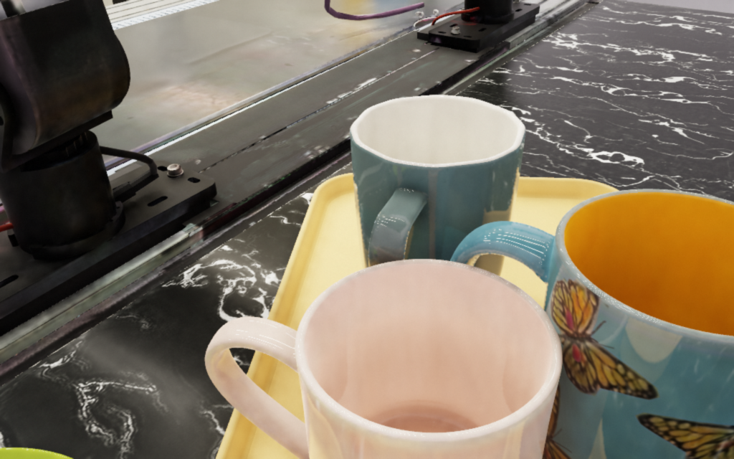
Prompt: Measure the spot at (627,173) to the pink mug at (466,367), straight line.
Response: approx 30.1 centimetres

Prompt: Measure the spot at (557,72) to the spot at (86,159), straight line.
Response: approx 51.8 centimetres

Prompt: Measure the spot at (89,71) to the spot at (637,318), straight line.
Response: approx 29.8 centimetres

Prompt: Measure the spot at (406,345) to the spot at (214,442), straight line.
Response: approx 10.2 centimetres

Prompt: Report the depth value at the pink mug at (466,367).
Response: Looks like 26.8 centimetres.

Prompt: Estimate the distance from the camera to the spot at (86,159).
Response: Looks like 37.4 centimetres.

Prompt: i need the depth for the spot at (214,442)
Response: Close to 29.1 centimetres.

